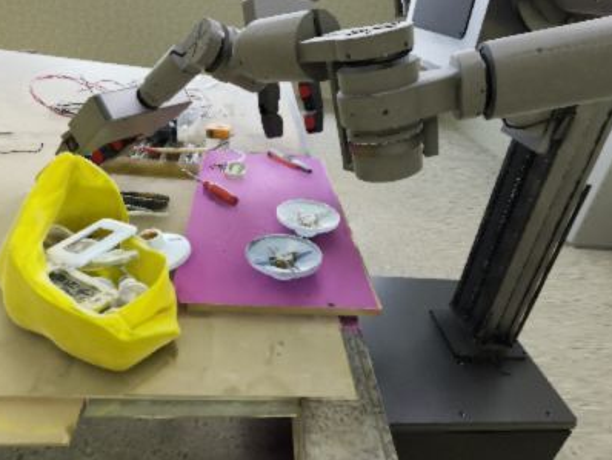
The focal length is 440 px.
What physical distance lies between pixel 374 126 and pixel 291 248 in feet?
1.053

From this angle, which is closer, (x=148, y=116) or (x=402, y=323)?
(x=148, y=116)

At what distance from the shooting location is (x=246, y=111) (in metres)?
1.511

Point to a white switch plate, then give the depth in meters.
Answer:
(77, 256), 0.578 meters

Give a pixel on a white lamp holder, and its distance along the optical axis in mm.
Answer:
(308, 217), 794 mm

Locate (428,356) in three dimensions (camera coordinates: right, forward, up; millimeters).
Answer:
(289, 1042, -299)

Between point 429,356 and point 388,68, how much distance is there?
31.90 inches

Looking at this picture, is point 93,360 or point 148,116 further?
point 148,116

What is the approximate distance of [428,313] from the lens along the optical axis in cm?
119.2

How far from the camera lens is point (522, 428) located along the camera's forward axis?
3.008ft

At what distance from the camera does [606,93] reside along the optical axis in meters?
0.412

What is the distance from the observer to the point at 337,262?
73.6 cm

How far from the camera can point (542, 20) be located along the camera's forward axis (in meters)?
0.584

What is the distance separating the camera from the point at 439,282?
4.383 feet

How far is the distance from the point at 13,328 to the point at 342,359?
41.1cm

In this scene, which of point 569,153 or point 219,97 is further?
point 219,97

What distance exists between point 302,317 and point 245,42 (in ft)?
1.204

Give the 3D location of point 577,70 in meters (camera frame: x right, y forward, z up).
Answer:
(0.239, 0.396, 0.141)

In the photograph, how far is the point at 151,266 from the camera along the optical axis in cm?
59.9
